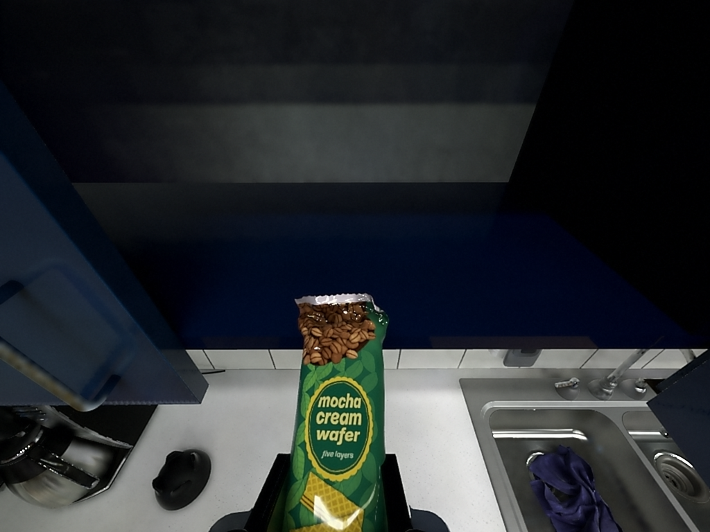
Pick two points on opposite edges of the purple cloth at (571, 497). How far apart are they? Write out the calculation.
Physical span: about 15.5 cm
Endpoints: (543, 512), (594, 486)
Apparent span = sqrt((594 - 543)^2 + (512 - 486)^2) = 57 px
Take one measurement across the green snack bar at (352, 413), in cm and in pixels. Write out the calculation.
Physical span: about 3.9 cm
Endpoints: (296, 412), (384, 414)
Apparent span = sqrt((384 - 296)^2 + (414 - 412)^2) = 88 px
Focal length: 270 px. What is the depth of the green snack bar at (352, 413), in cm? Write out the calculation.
Depth = focal length * physical span / apparent span = 270 * 3.9 / 88 = 12.0 cm
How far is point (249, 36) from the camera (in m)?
0.353
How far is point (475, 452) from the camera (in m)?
0.707
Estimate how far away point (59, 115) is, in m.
0.409
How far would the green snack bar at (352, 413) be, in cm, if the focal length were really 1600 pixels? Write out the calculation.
Depth = focal length * physical span / apparent span = 1600 * 3.9 / 88 = 70.9 cm
